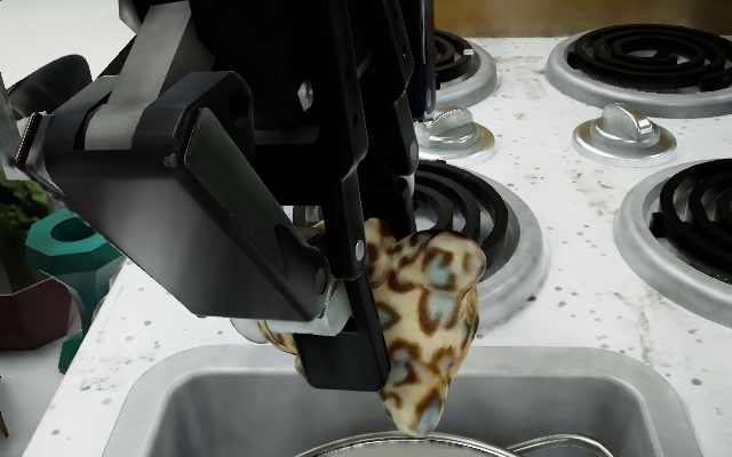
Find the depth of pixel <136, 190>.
0.122 m.

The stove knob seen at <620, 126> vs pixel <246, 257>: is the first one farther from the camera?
Yes.

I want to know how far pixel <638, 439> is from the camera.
0.268 m.

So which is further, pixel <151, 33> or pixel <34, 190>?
Pixel <34, 190>.

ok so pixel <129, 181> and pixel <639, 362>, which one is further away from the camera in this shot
Pixel <639, 362>.

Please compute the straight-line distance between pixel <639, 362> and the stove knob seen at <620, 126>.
0.179 m.

